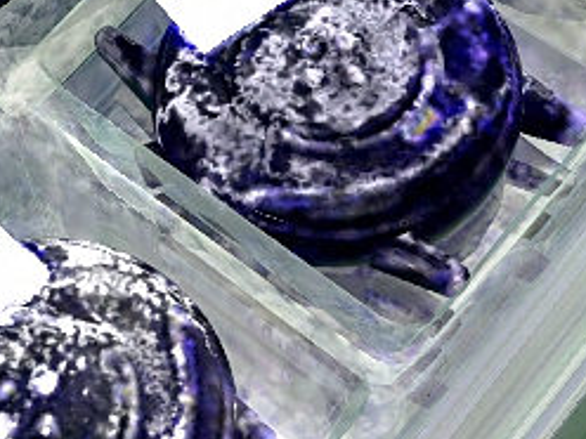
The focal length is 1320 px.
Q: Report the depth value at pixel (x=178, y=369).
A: The depth is 0.142 meters.
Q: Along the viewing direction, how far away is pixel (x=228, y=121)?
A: It's about 0.155 meters away.
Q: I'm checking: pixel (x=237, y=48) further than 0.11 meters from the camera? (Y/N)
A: Y
